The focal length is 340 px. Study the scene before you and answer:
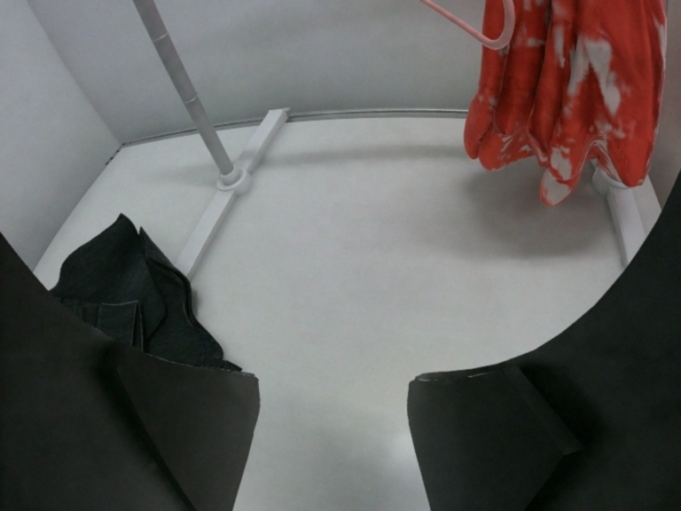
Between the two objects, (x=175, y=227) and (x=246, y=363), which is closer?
(x=246, y=363)

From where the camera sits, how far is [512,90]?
19.3cm

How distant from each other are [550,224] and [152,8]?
1.605 ft

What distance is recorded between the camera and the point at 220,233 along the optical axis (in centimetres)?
44.5

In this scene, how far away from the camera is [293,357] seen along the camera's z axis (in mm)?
316

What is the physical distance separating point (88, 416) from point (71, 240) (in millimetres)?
765

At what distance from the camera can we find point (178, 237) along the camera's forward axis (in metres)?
0.47

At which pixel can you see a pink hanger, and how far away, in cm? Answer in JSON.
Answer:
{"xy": [506, 30], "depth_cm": 10.0}

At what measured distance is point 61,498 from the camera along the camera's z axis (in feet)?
0.07

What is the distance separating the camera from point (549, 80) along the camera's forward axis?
163 millimetres

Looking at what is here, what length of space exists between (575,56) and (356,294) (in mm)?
277

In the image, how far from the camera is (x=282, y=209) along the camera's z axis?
440mm

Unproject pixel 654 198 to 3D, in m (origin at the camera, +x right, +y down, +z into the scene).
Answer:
(0.399, -0.073, 0.304)

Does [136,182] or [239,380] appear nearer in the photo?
[239,380]

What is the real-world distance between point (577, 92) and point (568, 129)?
2.7 cm

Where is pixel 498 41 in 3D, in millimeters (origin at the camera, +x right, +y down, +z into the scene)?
(63, -85, 109)

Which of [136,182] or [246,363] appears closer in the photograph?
[246,363]

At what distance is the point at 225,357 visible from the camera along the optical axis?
33.2cm
